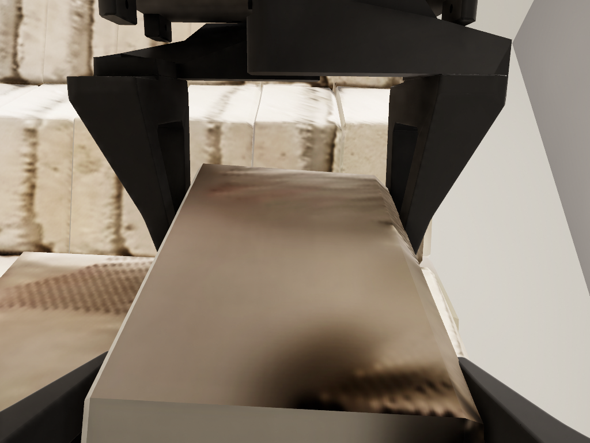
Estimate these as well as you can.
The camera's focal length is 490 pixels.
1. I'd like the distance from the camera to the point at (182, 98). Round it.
approx. 7 inches
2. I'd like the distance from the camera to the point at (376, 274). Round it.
approx. 5 inches
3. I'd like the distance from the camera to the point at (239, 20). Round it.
approx. 7 inches
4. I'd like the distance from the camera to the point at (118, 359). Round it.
approx. 4 inches
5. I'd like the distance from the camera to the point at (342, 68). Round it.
approx. 5 inches
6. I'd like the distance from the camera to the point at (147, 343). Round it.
approx. 4 inches
